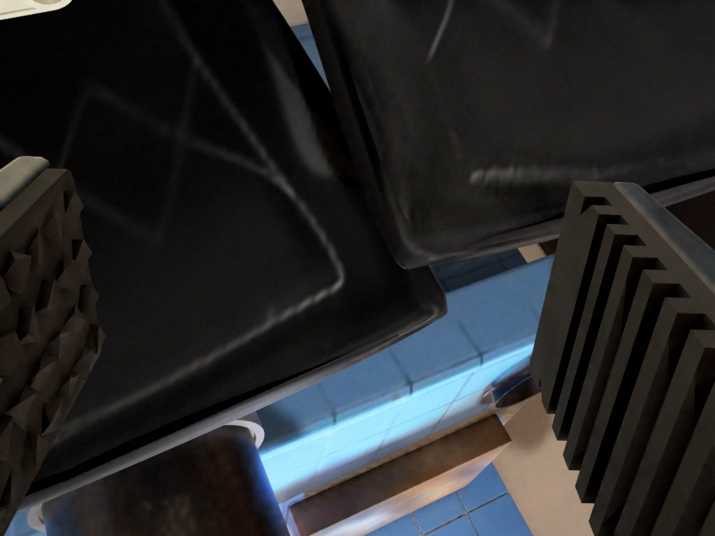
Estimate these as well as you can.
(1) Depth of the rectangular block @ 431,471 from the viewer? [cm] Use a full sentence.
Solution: The camera sees the rectangular block @ 431,471 at a depth of 112.1 cm.
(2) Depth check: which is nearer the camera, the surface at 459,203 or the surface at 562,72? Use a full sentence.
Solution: Weighing the surface at 459,203 against the surface at 562,72 for camera distance, the nearer is the surface at 459,203.
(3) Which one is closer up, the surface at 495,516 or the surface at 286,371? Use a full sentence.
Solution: In this photo, of the surface at 495,516 and the surface at 286,371, the one closer to the camera is the surface at 286,371.
